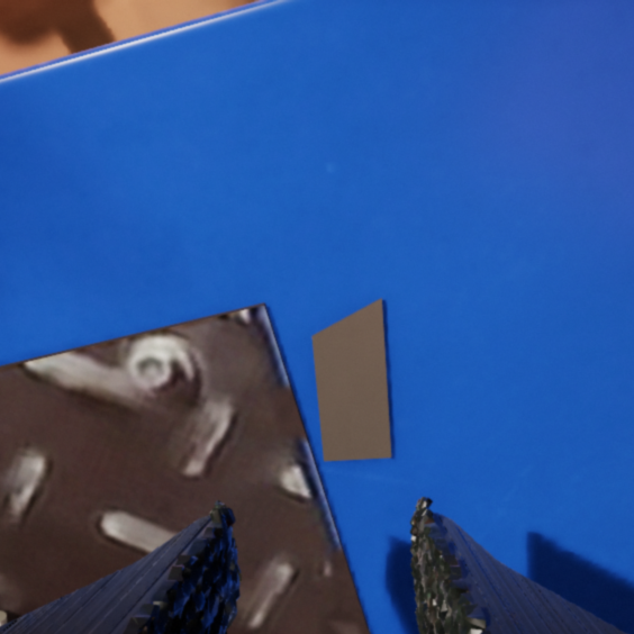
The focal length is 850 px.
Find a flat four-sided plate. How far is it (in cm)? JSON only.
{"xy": [353, 427], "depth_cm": 19.7}
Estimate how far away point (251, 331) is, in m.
0.188
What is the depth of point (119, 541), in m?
0.209
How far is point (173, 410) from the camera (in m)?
0.195
